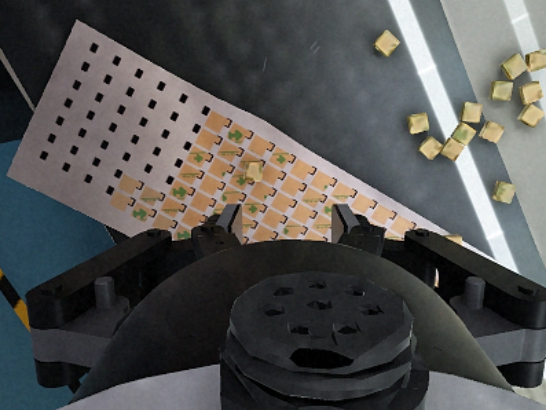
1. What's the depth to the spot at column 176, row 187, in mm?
That's 282mm.
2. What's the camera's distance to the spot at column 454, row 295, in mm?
136mm or so.
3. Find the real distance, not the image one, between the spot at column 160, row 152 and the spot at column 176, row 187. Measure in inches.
It comes to 0.9in.
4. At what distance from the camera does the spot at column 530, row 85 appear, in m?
Roughly 0.260m from the viewpoint.
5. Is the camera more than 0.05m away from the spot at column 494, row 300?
yes
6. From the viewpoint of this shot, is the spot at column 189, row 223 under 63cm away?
yes
